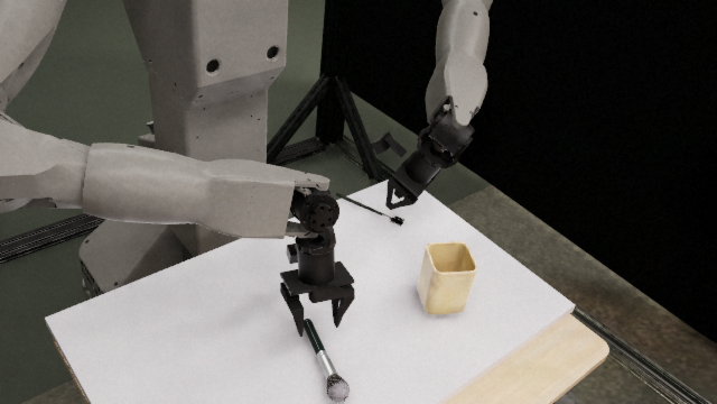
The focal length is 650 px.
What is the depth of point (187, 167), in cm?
89.0
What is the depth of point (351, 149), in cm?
275.9
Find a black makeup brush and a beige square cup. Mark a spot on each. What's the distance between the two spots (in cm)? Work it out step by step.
Black makeup brush: at (341, 388), depth ≈ 99.6 cm
Beige square cup: at (453, 259), depth ≈ 119.4 cm
Offset across the image ≈ 26.8 cm
Depth offset = 119.4 - 99.6 = 19.8 cm
Distance = sqrt(offset across the image^2 + depth offset^2) = sqrt(26.8^2 + 19.8^2) = 33.3 cm
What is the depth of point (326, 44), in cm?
252.2
